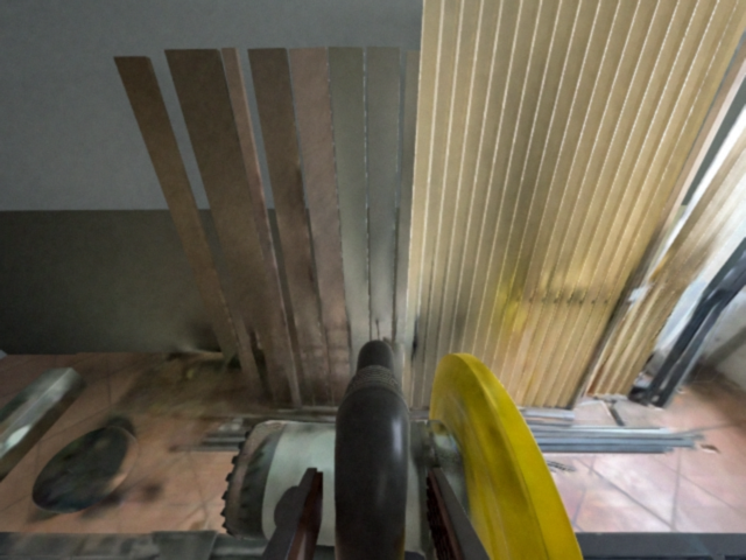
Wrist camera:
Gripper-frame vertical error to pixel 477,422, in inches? Down 0.6 in.
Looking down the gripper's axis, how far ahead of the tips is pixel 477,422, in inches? ~3.8 in.
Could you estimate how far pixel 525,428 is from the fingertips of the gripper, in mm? ~126 mm.
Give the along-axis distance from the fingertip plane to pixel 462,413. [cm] ~13.6 cm.
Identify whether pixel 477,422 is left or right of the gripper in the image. Right.
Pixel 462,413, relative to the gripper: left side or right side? Right.
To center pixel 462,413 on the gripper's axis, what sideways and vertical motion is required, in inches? Right 3.5 in, down 0.9 in.
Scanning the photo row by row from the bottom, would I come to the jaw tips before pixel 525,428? Yes.
